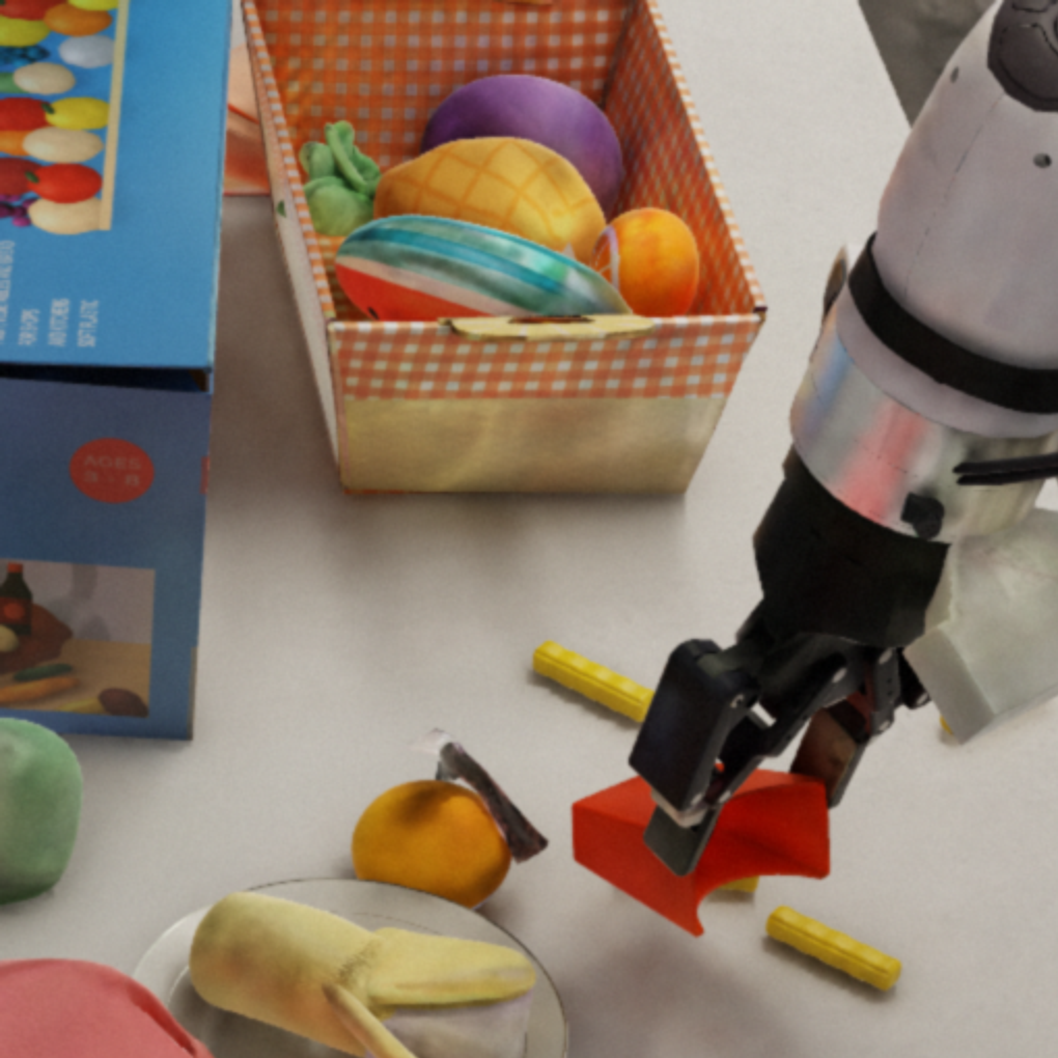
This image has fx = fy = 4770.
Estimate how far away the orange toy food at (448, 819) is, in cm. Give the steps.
Actual span ≈ 5.9 cm
Endpoints: (380, 881), (493, 779)
Span in pixels = √((493 − 380)² + (881 − 779)²) = 152 px
Depth = focal length × actual span / span in pixels = 4770 × 5.9 / 152 = 185.2 cm
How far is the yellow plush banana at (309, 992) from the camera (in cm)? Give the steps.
Actual span ≈ 12.2 cm
Endpoints: (189, 967), (524, 1039)
Span in pixels = √((524 − 189)² + (1039 − 967)²) = 343 px
Depth = focal length × actual span / span in pixels = 4770 × 12.2 / 343 = 169.7 cm
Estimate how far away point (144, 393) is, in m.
1.724
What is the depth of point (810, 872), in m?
1.727
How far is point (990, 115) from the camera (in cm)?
147.6
